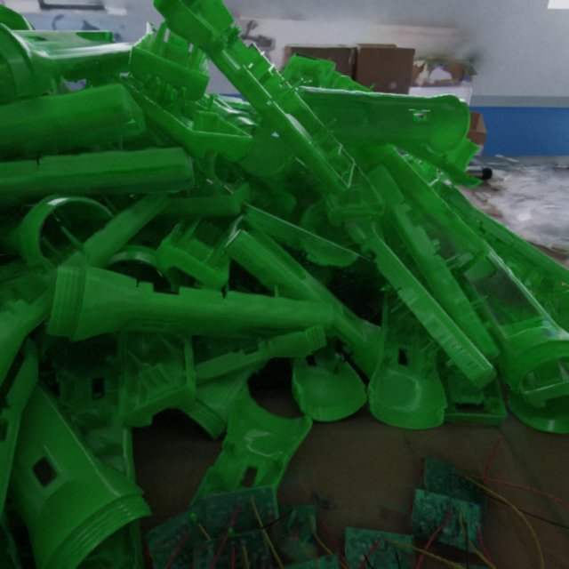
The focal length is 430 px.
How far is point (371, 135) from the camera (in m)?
0.36
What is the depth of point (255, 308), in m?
0.25
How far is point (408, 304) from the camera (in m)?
0.30
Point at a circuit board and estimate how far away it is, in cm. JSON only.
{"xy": [441, 484], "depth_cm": 25.5}
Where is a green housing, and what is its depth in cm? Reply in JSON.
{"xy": [96, 290], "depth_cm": 20.2}
